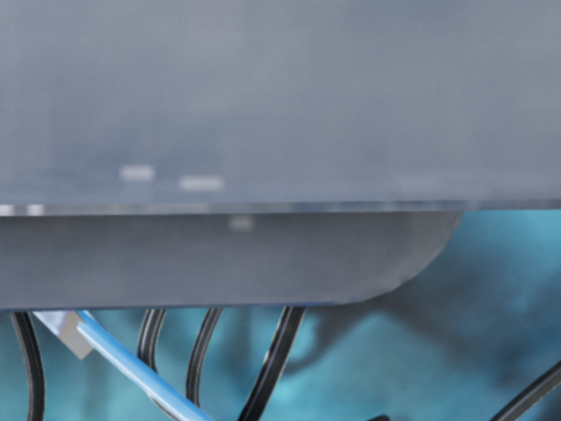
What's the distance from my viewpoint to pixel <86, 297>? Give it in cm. 13.4
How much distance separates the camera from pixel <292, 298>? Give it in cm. 13.6
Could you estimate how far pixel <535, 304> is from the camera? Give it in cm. 23.0
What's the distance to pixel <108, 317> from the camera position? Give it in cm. 22.4
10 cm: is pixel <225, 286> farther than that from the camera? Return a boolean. True
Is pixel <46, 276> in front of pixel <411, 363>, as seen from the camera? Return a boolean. True
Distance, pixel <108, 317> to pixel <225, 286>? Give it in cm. 10.0
